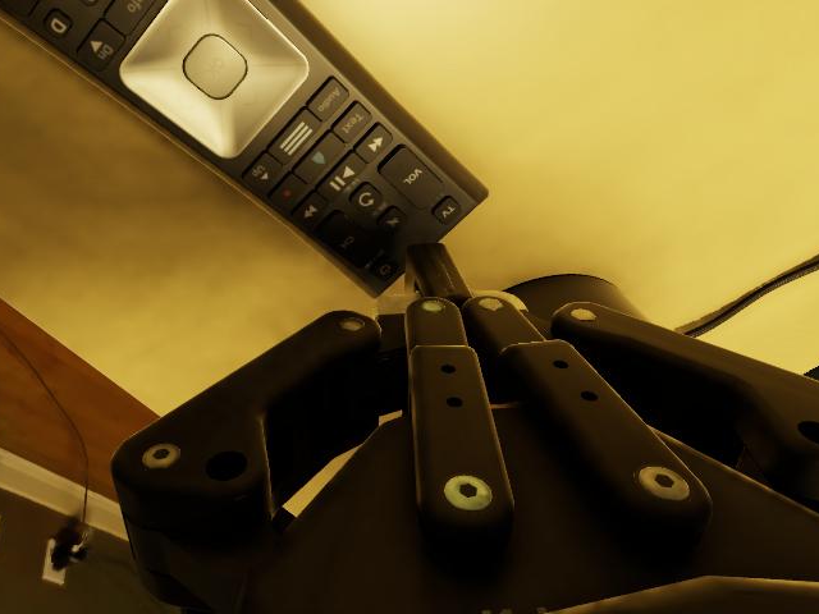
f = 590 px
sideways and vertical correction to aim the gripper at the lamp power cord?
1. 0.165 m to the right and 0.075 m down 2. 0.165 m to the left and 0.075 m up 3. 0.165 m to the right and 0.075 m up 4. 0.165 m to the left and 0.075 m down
1
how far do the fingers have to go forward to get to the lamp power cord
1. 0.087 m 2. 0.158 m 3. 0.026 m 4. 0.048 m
1
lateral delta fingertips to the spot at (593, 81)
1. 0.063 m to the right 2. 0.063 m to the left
1
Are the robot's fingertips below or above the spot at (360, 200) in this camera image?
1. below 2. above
1
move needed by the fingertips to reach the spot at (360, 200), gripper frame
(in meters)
0.018 m to the left, 0.019 m up and 0.009 m forward
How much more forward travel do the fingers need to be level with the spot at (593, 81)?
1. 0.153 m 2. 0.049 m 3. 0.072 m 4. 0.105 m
2
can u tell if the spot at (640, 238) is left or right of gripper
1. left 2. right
2
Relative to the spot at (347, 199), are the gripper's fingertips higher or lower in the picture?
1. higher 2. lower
2
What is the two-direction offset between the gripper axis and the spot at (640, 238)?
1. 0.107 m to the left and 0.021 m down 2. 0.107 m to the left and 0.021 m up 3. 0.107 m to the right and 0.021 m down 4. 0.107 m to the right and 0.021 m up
3
